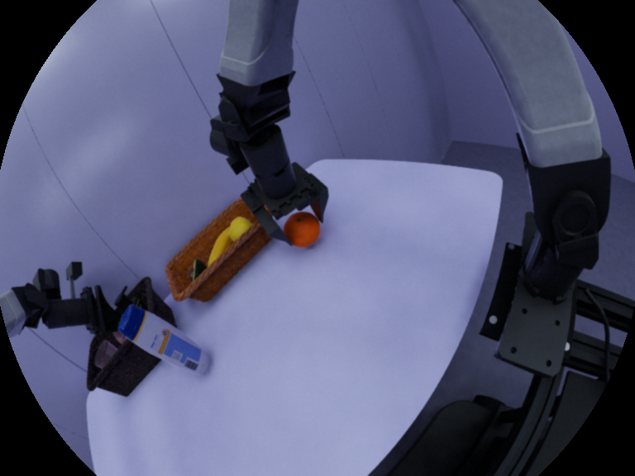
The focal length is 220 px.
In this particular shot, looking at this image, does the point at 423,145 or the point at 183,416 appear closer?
the point at 183,416

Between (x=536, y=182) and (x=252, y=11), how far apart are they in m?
0.239

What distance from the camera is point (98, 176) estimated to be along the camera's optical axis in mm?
324

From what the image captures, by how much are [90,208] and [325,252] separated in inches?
21.91

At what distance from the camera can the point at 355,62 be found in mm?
777

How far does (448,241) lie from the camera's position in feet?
1.032

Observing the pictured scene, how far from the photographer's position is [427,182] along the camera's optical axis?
0.444 m

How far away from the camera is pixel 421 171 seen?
1.587ft

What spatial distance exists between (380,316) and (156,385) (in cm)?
45.0

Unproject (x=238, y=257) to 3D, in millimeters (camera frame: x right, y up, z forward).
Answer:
(-164, -40, 444)

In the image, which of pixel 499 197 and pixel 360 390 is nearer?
pixel 360 390

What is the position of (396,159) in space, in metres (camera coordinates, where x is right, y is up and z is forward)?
(0.454, 0.449, 1.178)

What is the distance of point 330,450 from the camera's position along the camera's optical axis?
16.6 cm

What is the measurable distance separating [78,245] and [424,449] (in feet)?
3.621

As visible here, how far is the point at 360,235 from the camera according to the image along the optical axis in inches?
15.99

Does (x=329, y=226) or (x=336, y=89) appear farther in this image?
(x=336, y=89)

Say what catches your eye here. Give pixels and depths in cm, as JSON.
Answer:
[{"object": "orange tangerine", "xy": [304, 223], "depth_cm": 40.1}, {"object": "white bottle", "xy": [150, 335], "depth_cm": 22.4}]

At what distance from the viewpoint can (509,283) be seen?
178 millimetres
